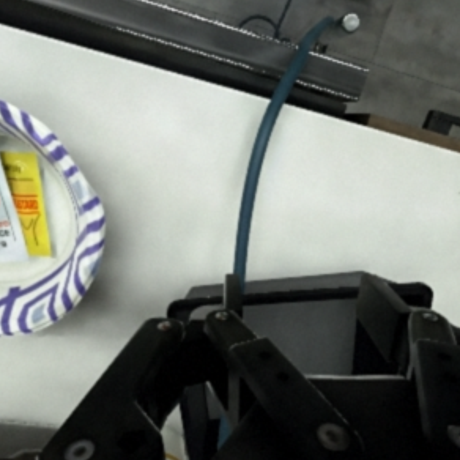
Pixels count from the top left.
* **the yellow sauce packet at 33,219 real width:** 2.0 cm.
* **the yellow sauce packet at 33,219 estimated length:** 6.8 cm.
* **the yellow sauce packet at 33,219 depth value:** 23.5 cm.
